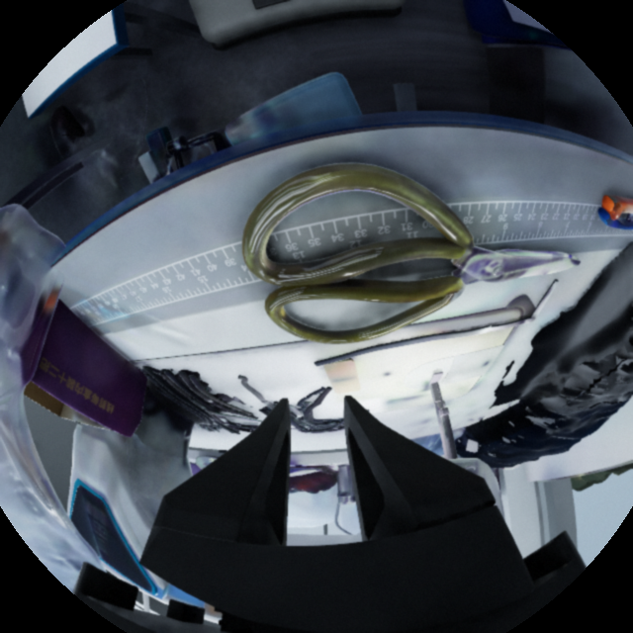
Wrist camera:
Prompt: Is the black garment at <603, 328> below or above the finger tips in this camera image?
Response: In the camera image, the black garment at <603, 328> is above the finger tips.

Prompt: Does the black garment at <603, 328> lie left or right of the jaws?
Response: Right, I think.

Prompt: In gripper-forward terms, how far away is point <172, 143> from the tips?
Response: 21.7 cm.

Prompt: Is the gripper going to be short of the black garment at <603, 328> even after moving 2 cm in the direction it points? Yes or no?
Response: Yes

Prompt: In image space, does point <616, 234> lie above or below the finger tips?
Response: In the image, point <616, 234> is above the finger tips.

